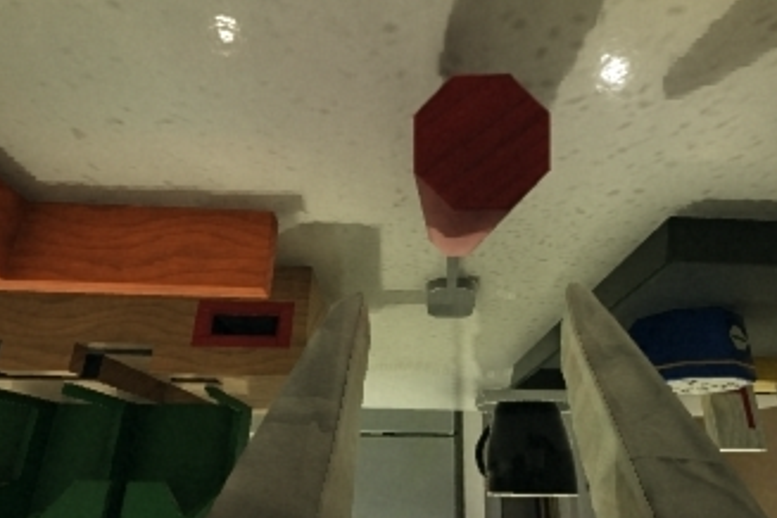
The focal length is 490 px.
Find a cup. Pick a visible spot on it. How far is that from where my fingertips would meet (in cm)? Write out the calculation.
Where the fingertips would meet: pixel (464, 312), depth ≈ 11.9 cm
Cup: pixel (516, 428), depth ≈ 47.9 cm
Ahead = object depth − fingertip depth = 47.9 − 11.9 = 36.0 cm
Right of the fingertips ≈ 8.3 cm
Down from the fingertips ≈ 12.6 cm
Straight-line distance = √(ahead² + right² + down²) = √(36.0² + 8.3² + 12.6²) = 39.0 cm
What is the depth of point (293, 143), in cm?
14.1
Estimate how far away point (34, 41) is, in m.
0.109
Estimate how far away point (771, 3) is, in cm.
9.9
